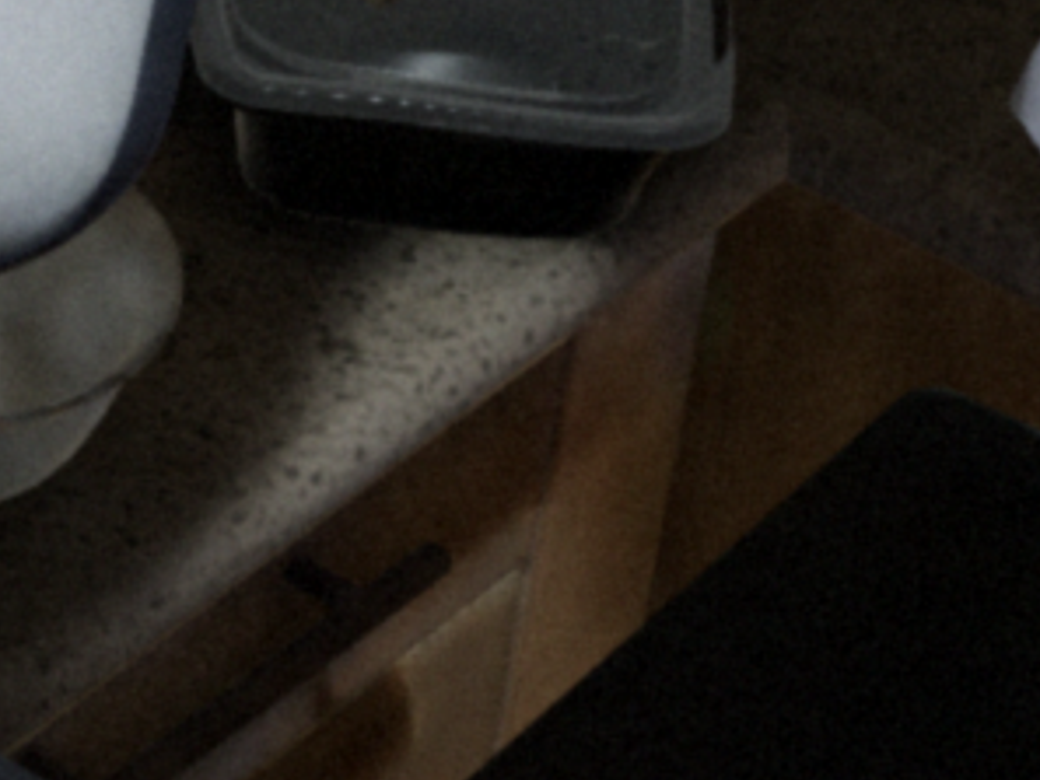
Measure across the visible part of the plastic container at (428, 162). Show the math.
True size ~ 12.0 cm
Opposite edges: (238, 146), (631, 206)
Size in pixels = sqrt((631 - 238)**2 + (206 - 146)**2) = 398 px
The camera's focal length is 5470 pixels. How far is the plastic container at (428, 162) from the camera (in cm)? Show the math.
Depth = focal length * true size / size in pixels = 5470 * 12.0 / 398 = 164.9 cm
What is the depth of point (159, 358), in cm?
159.3
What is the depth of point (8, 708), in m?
1.475
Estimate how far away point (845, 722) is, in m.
1.498
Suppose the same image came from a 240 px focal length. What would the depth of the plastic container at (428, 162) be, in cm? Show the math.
Depth = focal length * true size / size in pixels = 240 * 12.0 / 398 = 7.2 cm
